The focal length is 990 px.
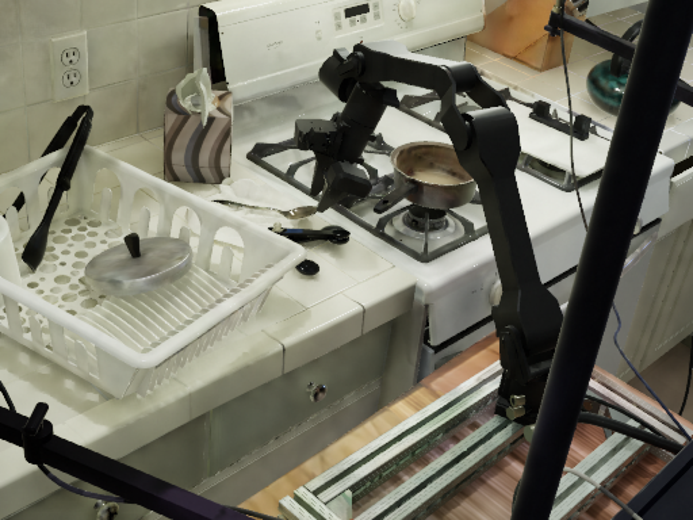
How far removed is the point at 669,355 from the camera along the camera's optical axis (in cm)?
298.2

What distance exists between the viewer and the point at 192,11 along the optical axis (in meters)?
1.788

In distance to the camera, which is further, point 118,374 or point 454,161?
point 454,161

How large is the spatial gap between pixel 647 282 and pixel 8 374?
1.628 meters

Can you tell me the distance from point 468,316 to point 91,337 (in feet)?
2.229

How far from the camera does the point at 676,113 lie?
86.14 inches

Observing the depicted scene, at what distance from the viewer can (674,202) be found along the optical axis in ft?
6.823

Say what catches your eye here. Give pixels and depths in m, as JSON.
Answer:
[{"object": "thick black cord", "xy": [585, 417], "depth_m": 1.262}, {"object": "silver pot lid", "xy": [104, 275], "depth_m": 1.362}, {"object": "burner grate", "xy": [474, 233], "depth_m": 1.658}, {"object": "tissue sheet", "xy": [202, 79], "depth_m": 1.644}, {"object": "cooking pot", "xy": [432, 175], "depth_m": 1.780}, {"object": "white dish rack", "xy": [100, 348], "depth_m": 1.195}]

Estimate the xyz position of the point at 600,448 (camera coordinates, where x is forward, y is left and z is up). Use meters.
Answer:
(1.276, -0.328, -0.244)

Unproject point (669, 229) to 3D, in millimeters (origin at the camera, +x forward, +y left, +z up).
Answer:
(2144, -702, 66)

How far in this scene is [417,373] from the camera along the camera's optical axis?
1.619 metres

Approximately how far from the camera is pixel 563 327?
0.700 meters

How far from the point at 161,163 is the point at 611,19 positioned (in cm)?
146.3

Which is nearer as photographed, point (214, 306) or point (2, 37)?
point (214, 306)

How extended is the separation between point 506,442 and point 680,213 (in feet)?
3.489

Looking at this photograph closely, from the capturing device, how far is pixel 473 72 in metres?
1.279

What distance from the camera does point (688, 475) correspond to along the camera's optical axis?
3.373ft
